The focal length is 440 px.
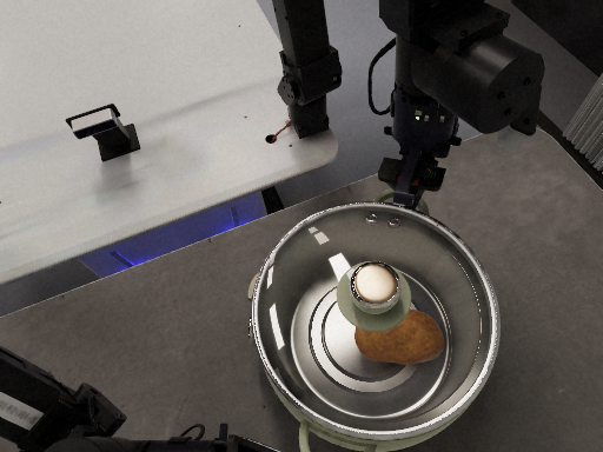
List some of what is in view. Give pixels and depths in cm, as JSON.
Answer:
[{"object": "clear lid", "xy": [373, 318], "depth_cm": 39.1}]

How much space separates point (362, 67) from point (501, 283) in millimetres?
1499

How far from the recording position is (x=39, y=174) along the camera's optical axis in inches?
28.39

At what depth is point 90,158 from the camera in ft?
2.397

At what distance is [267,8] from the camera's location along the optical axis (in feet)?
6.965

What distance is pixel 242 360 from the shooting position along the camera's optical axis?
55.1 centimetres

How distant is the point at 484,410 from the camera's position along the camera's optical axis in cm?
50.1

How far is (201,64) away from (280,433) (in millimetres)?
653

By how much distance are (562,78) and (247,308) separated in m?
1.762

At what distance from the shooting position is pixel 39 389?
37.6 cm

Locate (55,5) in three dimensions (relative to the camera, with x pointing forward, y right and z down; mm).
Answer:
(943, -532, -478)

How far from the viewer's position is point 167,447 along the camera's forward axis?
38.8 centimetres

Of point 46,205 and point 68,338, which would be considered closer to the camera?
point 68,338

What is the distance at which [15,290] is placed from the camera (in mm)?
1470

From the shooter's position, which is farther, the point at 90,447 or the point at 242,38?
the point at 242,38

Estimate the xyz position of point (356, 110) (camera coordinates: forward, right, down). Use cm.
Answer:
(175.1, 22.0, -46.6)

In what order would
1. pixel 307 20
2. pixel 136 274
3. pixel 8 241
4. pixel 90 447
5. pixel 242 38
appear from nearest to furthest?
pixel 90 447, pixel 307 20, pixel 136 274, pixel 8 241, pixel 242 38

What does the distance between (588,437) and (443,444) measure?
158 mm
